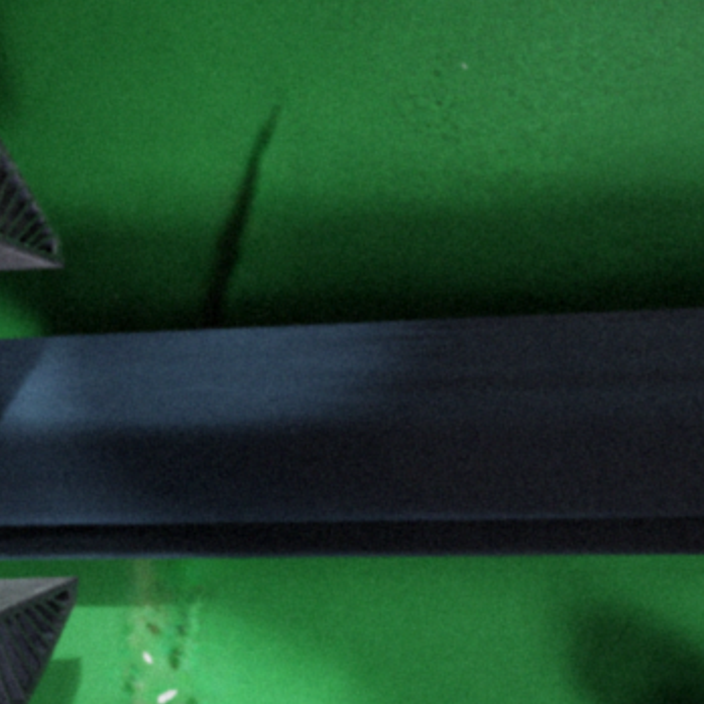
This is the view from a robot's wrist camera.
[request] Compute the norm of the vector from the spot at pixel (579, 362) to the spot at pixel (341, 458). I need it in cm. A rough figure will do. Answer in a sentence.
[reply] The real-world distance between the spot at pixel (579, 362) and the spot at pixel (341, 458) is approximately 5 centimeters.
[request] Please tell me whether the spot at pixel (204, 146) or the spot at pixel (341, 458) is farther from the camera. Answer in a sentence.
[reply] Looking at the spot at pixel (204, 146) and the spot at pixel (341, 458), the one further back is the spot at pixel (204, 146).
[request] Tell me how far into the scene the spot at pixel (579, 362) sits, measured from the camera. I need it in cm. A rough figure will do. Answer in a sentence.
[reply] Measured from the camera, the spot at pixel (579, 362) is 18 centimeters away.
[request] Which one is less deep in the scene, the spot at pixel (505, 180) or the spot at pixel (624, 349)? Answer in a sentence.
[reply] In the comparison between the spot at pixel (505, 180) and the spot at pixel (624, 349), the closer to the camera is the spot at pixel (624, 349).
[request] What's the distance from my viewpoint to the spot at pixel (489, 287) in cm? A rough figure will do. Answer in a sentence.
[reply] The spot at pixel (489, 287) sits 21 centimeters from the camera.
